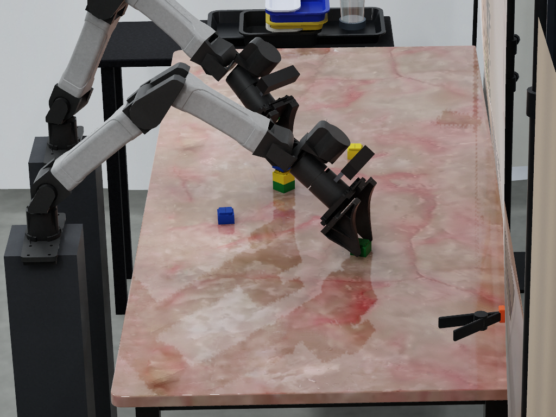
Give me the range from the camera to the point at (411, 148). Around 4.56 m
Give me the range from the camera to the point at (534, 396). Around 2.50 m
Estimate the distance between the camera and the point at (140, 343). Around 3.80 m
